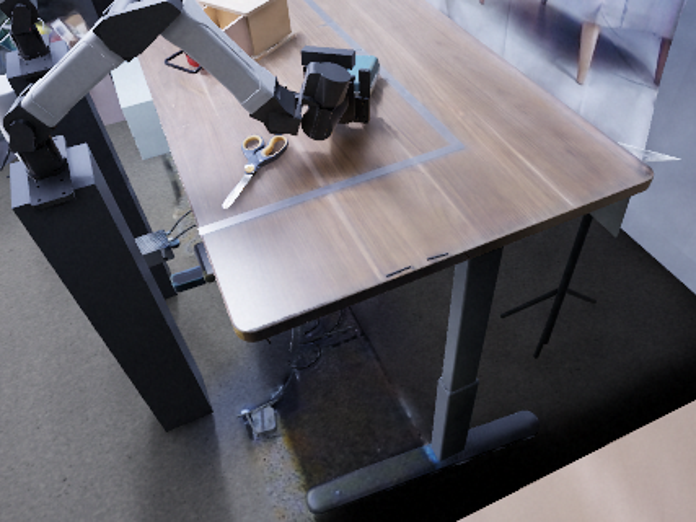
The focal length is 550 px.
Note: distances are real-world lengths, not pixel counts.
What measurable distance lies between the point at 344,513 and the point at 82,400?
0.88 metres

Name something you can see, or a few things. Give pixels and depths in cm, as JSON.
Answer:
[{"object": "scissors", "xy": [251, 155], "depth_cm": 100.0}]

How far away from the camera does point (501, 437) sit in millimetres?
1486

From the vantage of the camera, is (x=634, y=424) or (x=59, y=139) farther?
(x=634, y=424)

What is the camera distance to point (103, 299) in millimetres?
1181

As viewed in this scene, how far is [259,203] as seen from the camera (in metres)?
0.93

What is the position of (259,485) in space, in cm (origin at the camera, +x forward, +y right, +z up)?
(148.2, -23.6, -60.1)

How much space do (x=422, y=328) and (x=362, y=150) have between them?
2.993 ft

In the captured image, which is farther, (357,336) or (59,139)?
(357,336)

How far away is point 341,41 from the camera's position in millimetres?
1307

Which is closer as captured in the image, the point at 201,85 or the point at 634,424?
the point at 201,85

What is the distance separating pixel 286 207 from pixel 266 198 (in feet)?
0.15

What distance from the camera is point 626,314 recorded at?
177.4 cm

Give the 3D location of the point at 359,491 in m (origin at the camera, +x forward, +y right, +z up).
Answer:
(1.417, 0.030, -0.594)

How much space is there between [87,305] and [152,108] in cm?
143.5

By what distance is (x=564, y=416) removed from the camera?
1552mm

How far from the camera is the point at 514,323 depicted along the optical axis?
1.78 meters

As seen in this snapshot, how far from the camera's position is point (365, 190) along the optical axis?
3.068ft
